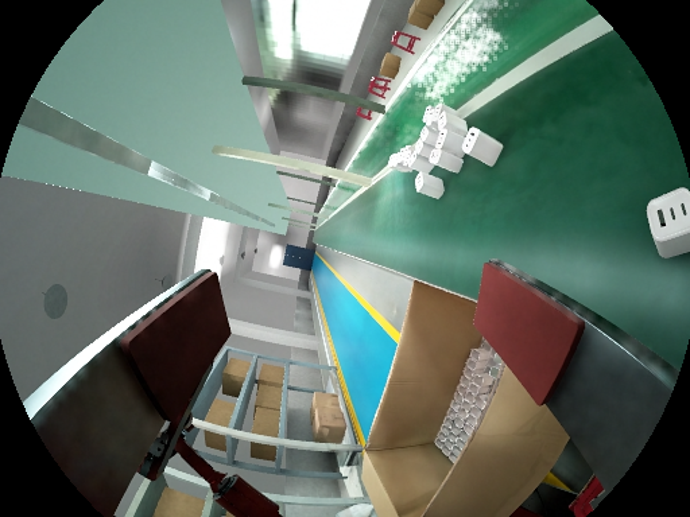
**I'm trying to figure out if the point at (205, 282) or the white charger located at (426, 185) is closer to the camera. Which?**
The point at (205, 282).

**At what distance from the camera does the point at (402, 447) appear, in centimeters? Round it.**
Roughly 61 centimeters.

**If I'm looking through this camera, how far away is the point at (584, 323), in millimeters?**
Roughly 30 millimeters.

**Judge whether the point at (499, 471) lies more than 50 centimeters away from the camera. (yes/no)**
No.

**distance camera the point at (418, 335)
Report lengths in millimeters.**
Roughly 601 millimeters.

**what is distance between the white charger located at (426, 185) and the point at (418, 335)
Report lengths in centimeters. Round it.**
Roughly 38 centimeters.

